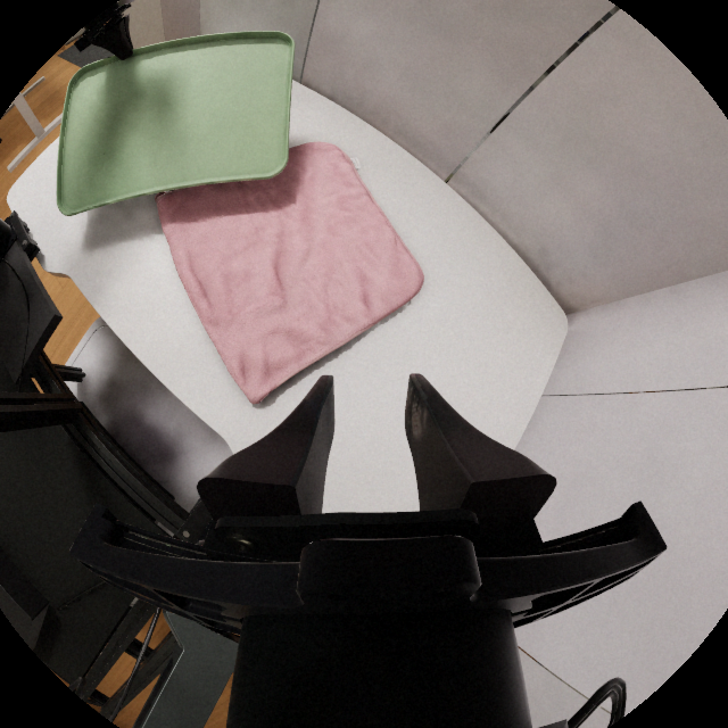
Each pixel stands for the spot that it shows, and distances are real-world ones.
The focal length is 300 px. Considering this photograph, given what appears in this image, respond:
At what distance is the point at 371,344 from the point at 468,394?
0.181 m

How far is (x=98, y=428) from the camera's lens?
312 millimetres

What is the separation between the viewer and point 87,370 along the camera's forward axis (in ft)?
2.004

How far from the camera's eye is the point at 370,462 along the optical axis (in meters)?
0.414

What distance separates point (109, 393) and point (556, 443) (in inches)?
41.60

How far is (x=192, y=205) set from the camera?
360 mm

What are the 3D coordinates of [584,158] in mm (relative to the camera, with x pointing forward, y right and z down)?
(299, 337, -314)

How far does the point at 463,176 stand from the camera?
1.585 feet

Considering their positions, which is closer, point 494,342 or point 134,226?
point 134,226

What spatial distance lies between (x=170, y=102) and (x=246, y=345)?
387 millimetres

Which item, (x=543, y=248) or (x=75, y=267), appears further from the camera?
(x=543, y=248)

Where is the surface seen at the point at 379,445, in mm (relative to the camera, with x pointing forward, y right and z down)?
(421, 22, 116)

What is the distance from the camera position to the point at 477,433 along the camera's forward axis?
0.252ft

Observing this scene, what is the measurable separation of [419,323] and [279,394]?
0.761 feet

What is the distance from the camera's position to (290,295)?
0.394 meters

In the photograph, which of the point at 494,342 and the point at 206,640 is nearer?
the point at 206,640

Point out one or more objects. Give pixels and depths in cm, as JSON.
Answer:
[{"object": "pink towel", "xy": [237, 250], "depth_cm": 37.5}, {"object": "green tray", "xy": [217, 132], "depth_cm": 30.0}]

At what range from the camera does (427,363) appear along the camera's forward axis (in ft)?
1.488
